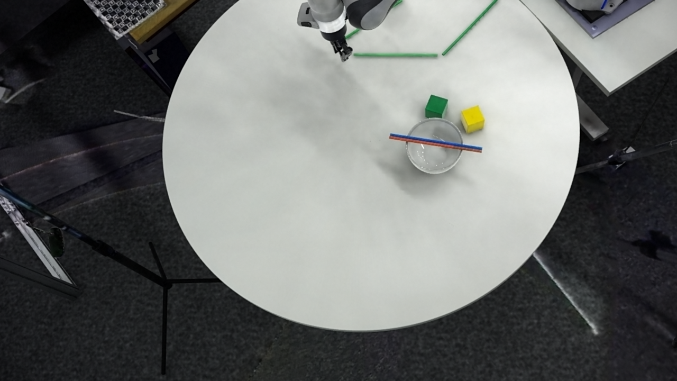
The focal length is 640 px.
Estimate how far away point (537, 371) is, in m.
2.246
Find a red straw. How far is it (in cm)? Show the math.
Position in the image: (400, 138)
Edge pixels: (389, 137), (481, 151)
Apparent span = √((481 − 389)² + (151 − 137)²) = 93 px
True span ≈ 24.5 cm
Distance from the camera = focal length × true span ÷ apparent span = 640 × 24.5 ÷ 93 = 168.6 cm
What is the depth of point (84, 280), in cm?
259.8
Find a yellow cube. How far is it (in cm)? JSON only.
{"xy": [470, 115], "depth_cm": 176.2}
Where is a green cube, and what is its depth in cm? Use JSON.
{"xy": [436, 102], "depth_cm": 179.0}
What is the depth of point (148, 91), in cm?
287.4
